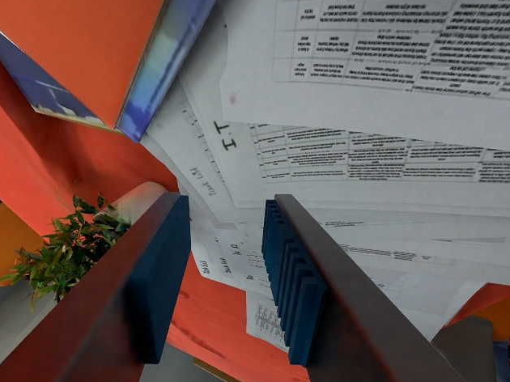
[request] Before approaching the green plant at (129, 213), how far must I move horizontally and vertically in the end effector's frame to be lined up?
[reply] 14.3 centimeters left, 9.2 centimeters down.
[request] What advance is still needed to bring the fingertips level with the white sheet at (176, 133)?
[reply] 20.0 centimeters.
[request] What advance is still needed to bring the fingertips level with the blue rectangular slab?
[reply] 13.5 centimeters.
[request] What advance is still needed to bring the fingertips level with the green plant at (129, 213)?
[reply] 23.7 centimeters.
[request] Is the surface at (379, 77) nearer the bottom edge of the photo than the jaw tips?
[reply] No.
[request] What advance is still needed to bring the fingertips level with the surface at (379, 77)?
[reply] 11.5 centimeters.
